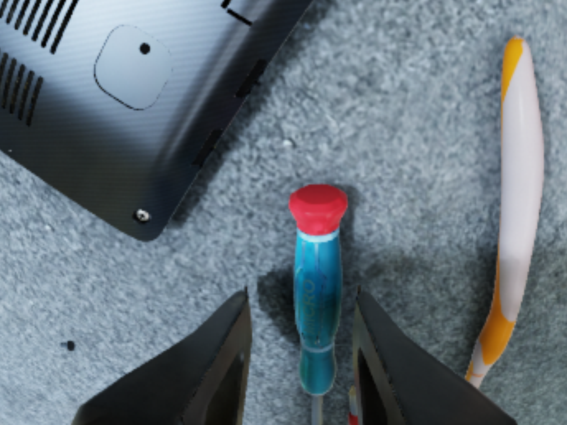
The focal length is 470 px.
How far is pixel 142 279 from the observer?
0.157 m

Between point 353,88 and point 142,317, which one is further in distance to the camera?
point 142,317

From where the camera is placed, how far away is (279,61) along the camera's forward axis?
4.63 inches

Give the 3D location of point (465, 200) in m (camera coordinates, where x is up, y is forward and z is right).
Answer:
(0.003, 0.134, 0.055)

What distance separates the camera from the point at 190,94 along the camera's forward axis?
10.3 cm

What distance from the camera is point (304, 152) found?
5.10 inches

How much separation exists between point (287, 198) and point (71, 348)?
0.374 feet

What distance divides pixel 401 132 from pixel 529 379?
13.0cm

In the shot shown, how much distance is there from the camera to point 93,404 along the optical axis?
74 millimetres

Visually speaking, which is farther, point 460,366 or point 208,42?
point 460,366

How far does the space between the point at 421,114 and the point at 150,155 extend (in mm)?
72

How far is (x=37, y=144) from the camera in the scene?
4.58 inches

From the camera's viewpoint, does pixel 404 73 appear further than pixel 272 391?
No

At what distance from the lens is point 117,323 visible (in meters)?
0.169

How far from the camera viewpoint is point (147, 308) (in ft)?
0.536

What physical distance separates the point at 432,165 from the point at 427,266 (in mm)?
36

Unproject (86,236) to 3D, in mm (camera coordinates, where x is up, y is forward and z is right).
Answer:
(-9, 150, -67)
